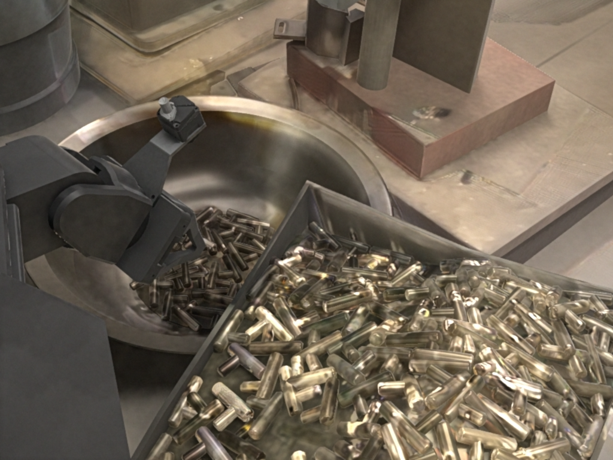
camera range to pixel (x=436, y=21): 116.0 centimetres
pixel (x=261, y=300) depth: 79.9 centimetres
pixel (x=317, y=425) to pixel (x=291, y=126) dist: 60.8 centimetres
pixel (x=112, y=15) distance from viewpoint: 145.9 centimetres
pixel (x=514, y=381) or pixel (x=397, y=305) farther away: pixel (x=397, y=305)
